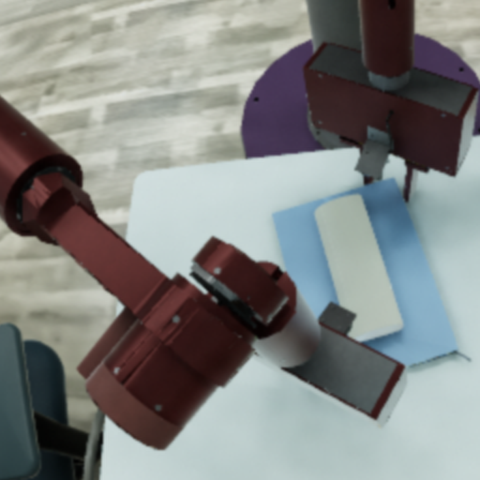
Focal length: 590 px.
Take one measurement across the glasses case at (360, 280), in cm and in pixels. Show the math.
Physical span ≈ 15.4 cm
Edges: (336, 198), (378, 337)
Span in pixels = √((378 − 336)² + (337 − 198)²) = 145 px
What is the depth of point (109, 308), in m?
1.514
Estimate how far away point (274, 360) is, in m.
0.373
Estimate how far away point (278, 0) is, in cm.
197.2
